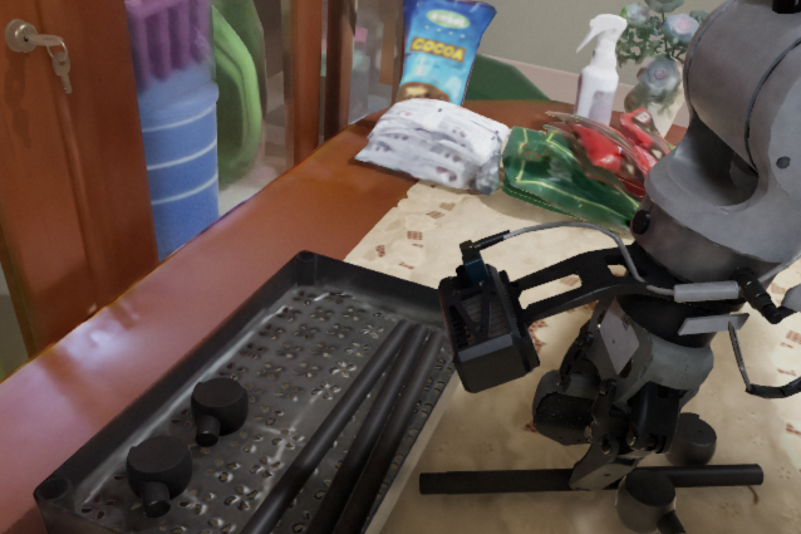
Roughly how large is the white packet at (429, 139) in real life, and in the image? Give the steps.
Physical span ≈ 14.7 cm
Opposite edges: (376, 122), (500, 162)
Span in pixels = √((500 − 376)² + (162 − 122)²) = 130 px
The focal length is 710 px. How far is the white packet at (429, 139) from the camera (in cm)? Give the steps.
Depth = focal length × physical span ÷ span in pixels = 710 × 14.7 ÷ 130 = 80.3 cm
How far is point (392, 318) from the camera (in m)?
0.58
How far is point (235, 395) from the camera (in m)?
0.45
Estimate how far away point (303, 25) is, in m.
0.81
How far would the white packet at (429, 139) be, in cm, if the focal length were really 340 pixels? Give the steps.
Depth = focal length × physical span ÷ span in pixels = 340 × 14.7 ÷ 130 = 38.4 cm
